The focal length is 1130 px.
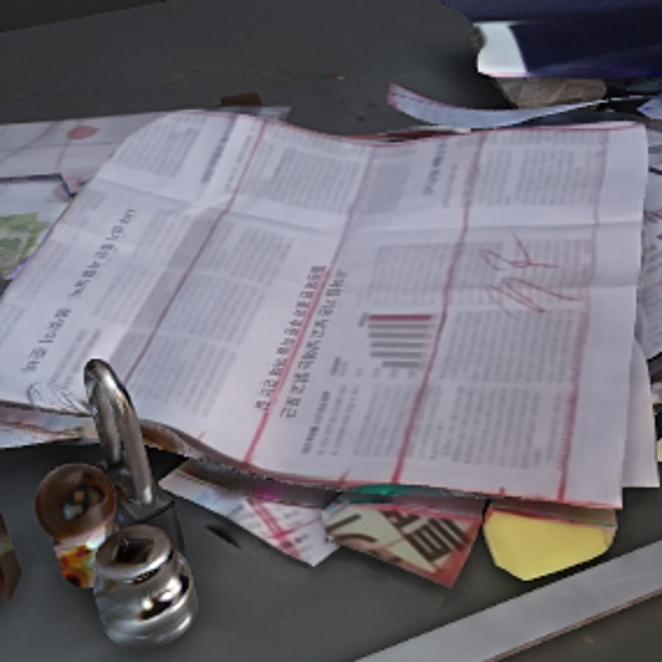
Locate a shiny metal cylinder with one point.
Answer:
(141, 583)

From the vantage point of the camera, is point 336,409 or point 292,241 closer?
point 336,409

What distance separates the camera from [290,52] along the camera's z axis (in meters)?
1.14

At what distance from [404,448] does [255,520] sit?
0.08 metres

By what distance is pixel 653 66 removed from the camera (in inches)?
34.73

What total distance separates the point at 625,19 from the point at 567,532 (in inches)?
21.31

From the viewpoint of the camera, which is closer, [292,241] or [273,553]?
[273,553]

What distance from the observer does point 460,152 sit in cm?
74.0

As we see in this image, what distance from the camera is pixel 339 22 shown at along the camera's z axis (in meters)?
1.21

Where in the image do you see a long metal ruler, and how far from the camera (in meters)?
(499,628), 0.465 meters

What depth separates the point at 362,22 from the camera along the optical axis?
1196 millimetres

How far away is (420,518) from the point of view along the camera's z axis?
20.71 inches

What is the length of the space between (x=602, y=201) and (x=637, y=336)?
0.351 ft

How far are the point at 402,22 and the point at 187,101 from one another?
263mm

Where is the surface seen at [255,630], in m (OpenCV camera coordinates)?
(-0.033, 0.130, 0.484)

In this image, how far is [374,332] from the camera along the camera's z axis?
631 mm

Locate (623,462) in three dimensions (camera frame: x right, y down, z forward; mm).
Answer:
(136, 62, 532)

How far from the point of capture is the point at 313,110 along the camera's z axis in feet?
3.27

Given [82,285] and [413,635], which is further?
[82,285]
